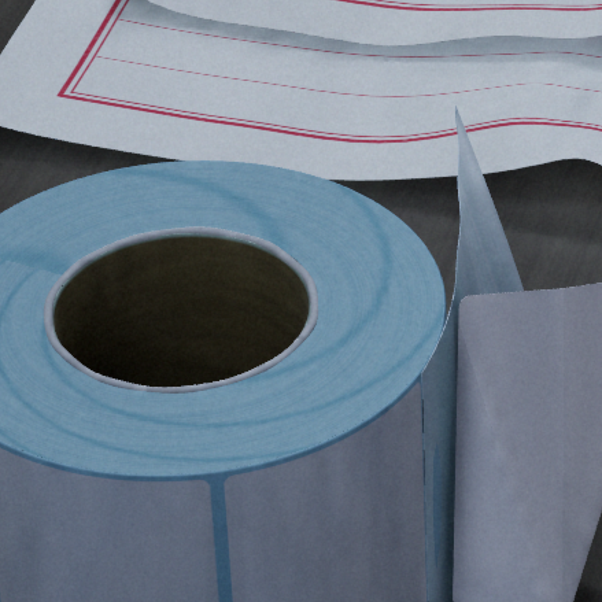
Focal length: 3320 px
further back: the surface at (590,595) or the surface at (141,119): The surface at (141,119).
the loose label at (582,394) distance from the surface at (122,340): 79 millimeters.
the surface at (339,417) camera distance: 518 millimeters.
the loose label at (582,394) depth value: 555 millimeters.
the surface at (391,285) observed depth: 545 millimeters.
